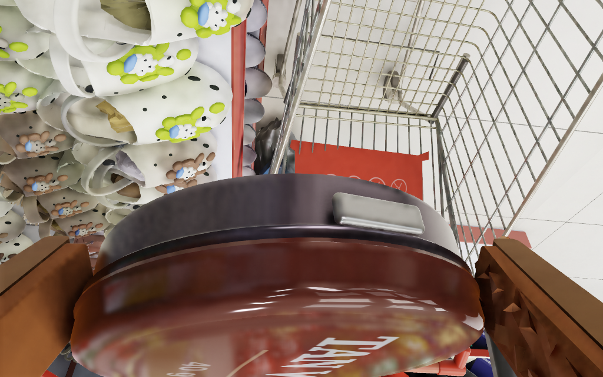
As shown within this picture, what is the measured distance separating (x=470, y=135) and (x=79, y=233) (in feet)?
4.540

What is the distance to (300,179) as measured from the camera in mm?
47

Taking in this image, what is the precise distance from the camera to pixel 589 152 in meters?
1.569

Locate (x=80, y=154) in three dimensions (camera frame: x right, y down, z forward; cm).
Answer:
(-29.5, -4.6, 50.7)

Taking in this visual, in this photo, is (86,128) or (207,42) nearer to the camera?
(207,42)

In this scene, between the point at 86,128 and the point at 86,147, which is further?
the point at 86,147

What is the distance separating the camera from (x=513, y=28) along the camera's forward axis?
1.151m

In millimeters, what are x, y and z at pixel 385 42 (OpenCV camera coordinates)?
(263, -459, 1191)

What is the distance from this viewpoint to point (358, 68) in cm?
126.5

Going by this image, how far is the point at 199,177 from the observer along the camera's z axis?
1.801 ft

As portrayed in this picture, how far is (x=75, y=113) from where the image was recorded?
0.484 metres

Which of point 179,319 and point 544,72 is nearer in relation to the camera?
point 179,319

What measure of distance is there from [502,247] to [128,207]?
64.0cm

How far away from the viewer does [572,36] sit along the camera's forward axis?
1.169 metres

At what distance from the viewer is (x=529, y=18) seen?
3.693ft

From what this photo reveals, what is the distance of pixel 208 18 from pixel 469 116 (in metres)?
0.551

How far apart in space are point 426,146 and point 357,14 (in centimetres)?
65.1
